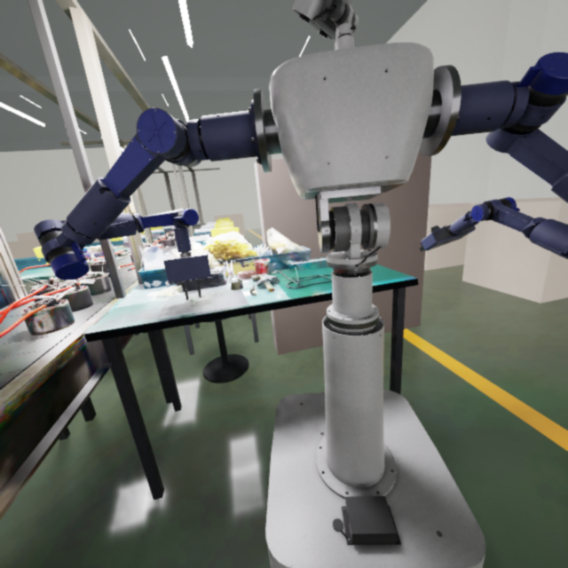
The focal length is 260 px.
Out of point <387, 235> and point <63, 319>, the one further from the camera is point <63, 319>.
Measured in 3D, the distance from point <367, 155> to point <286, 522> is 0.928 meters.
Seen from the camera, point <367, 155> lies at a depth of 0.515 meters.
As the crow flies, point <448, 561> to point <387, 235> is 0.759 meters.
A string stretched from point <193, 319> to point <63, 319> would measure 0.422 meters.
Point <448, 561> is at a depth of 0.594 meters.
